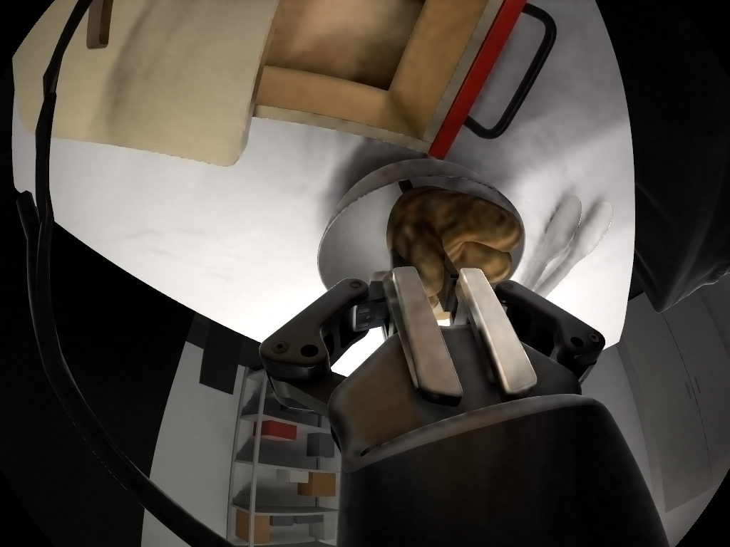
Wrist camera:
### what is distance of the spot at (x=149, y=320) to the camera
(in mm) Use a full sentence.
In this image, the depth of the spot at (x=149, y=320) is roughly 581 millimetres.

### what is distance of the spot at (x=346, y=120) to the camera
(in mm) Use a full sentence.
In this image, the depth of the spot at (x=346, y=120) is roughly 107 millimetres.

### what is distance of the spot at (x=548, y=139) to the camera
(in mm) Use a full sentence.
In this image, the depth of the spot at (x=548, y=139) is roughly 193 millimetres.

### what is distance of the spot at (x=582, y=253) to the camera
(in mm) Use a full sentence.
In this image, the depth of the spot at (x=582, y=253) is roughly 266 millimetres.

